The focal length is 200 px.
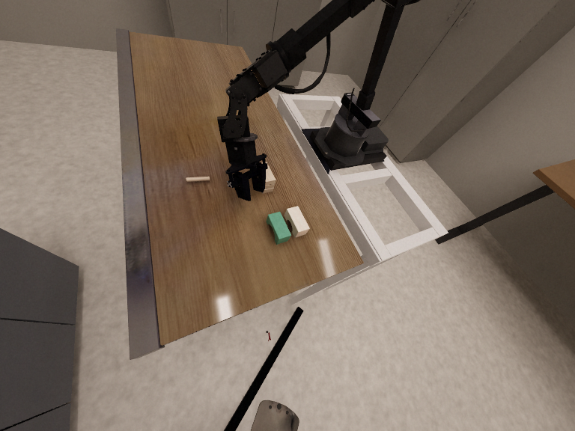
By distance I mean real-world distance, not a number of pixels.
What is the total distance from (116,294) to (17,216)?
643 mm

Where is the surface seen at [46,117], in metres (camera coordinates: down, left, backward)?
(-0.639, 1.568, -1.285)

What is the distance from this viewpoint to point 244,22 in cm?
161.8

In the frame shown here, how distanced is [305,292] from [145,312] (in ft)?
2.171

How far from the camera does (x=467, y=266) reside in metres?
1.545

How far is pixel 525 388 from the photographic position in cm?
116.1

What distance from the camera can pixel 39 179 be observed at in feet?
3.530

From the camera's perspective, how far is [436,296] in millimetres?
1332

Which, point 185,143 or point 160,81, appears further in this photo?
point 160,81

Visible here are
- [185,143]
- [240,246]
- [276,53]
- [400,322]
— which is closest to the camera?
[276,53]

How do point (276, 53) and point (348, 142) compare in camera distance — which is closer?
point (276, 53)

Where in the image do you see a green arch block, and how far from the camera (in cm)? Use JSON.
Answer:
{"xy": [280, 236], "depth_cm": 39.0}

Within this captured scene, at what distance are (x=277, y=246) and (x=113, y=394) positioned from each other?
0.947 meters

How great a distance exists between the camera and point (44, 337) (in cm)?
62.8

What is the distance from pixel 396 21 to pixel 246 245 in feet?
1.542

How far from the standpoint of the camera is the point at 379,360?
1.042 meters

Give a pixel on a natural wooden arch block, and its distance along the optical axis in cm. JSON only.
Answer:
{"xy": [296, 220], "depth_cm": 41.9}

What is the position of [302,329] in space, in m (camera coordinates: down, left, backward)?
(0.591, -0.076, -1.024)

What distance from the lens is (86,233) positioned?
100.0 centimetres
